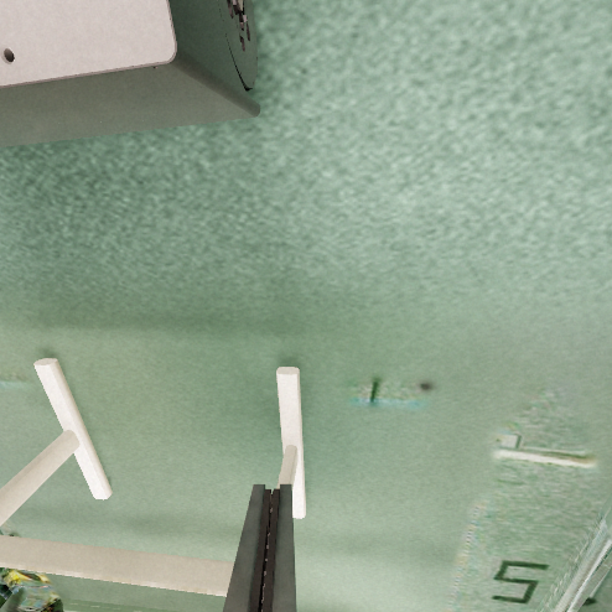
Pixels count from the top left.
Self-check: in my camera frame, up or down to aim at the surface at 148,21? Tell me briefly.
That's a move up.
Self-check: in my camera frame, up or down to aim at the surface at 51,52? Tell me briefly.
That's a move up.
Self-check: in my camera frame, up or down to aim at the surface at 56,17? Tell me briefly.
That's a move up.
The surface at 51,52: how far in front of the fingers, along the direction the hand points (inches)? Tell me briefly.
9.8 inches ahead.
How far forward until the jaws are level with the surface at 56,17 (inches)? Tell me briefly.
Approximately 9.7 inches.
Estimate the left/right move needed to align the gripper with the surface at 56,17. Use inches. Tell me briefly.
My estimate is 7.1 inches left.
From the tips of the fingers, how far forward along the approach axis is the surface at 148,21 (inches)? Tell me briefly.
I'd say 9.3 inches.
